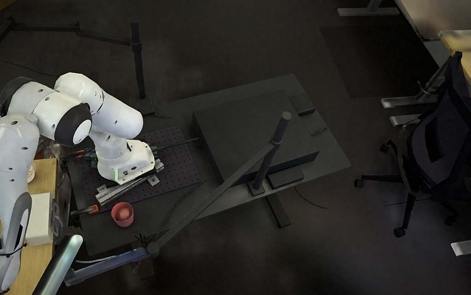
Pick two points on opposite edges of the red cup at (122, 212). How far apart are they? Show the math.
True size ≈ 9.6 cm
Endpoints: (122, 202), (122, 227)
Size in pixels = 227 - 202 = 25 px
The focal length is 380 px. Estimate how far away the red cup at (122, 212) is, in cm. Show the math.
Distance = focal length × true size / size in pixels = 380 × 9.6 / 25 = 145.9 cm
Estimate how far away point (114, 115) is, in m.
1.15
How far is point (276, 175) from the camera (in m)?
1.64
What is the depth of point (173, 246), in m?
2.18
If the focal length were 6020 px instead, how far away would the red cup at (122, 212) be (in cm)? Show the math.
Distance = focal length × true size / size in pixels = 6020 × 9.6 / 25 = 2311.7 cm
